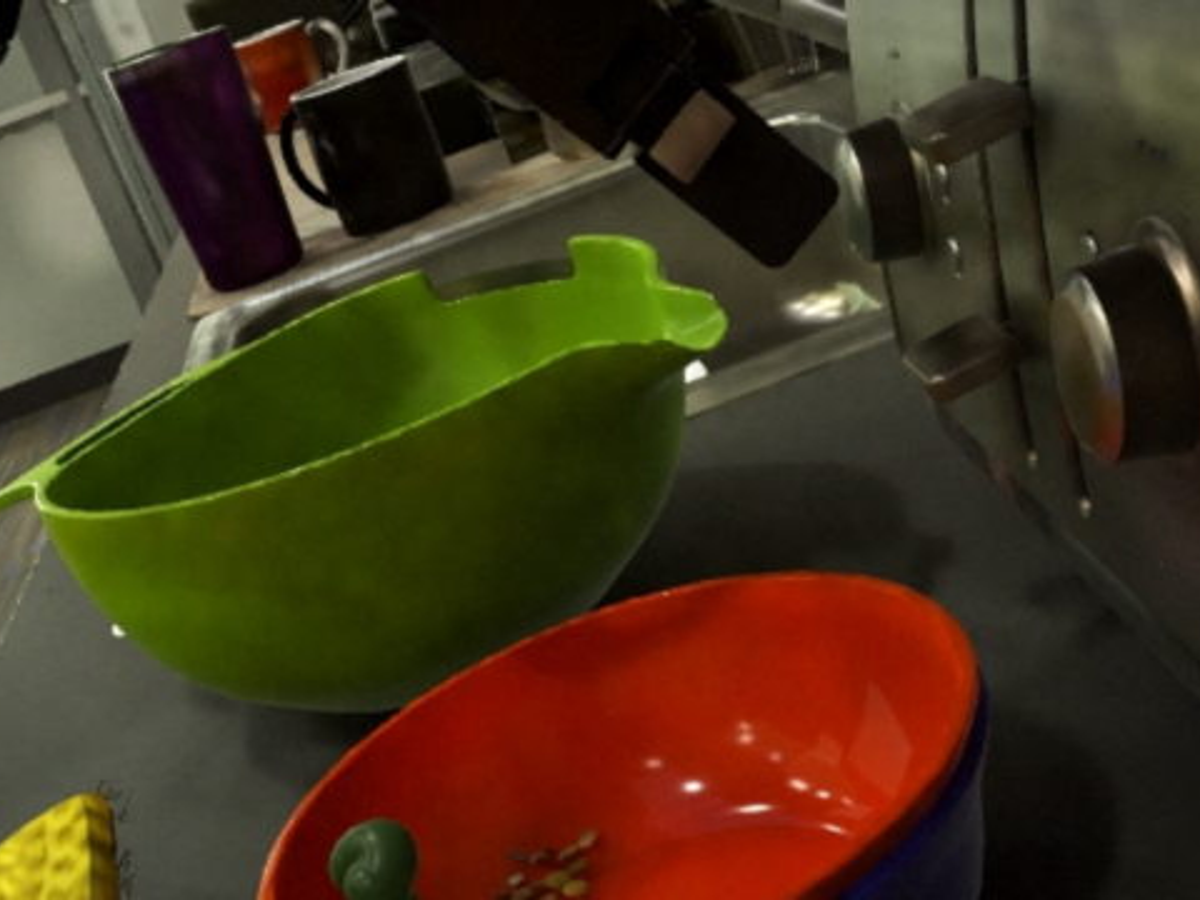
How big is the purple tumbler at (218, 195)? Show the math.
Real size ≈ 16.1 cm
Edge pixels: (164, 45), (252, 287)
Size in the image = √((252 - 164)² + (287 - 45)²) = 258 px
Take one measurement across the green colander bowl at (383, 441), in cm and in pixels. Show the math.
Real size ≈ 17.9 cm
Edge pixels: (121, 629), (727, 318)
Size in the image = √((727 - 121)² + (629 - 318)²) = 681 px
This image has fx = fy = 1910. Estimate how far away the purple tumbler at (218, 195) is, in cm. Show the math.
Distance = focal length · real size / size in the image = 1910 · 16.1 / 258 = 119.2 cm
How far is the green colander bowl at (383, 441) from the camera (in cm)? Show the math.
Distance = focal length · real size / size in the image = 1910 · 17.9 / 681 = 50.2 cm
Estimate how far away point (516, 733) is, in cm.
41.7
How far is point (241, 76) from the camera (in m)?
1.226
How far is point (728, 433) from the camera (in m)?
0.668
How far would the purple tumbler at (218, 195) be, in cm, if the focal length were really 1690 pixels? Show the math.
Distance = focal length · real size / size in the image = 1690 · 16.1 / 258 = 105.5 cm
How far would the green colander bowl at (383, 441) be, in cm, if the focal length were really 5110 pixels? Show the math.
Distance = focal length · real size / size in the image = 5110 · 17.9 / 681 = 134.3 cm
